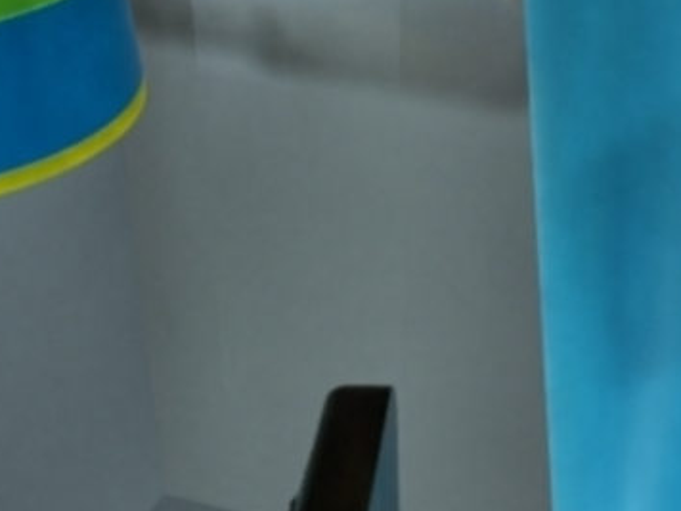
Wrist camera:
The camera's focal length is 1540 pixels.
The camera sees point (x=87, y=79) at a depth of 27.7cm.
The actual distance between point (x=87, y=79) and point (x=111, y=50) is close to 0.9cm.
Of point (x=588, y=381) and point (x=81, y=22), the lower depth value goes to point (x=588, y=381).
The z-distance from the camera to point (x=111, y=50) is 28.4cm.
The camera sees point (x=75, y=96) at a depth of 27.5cm.
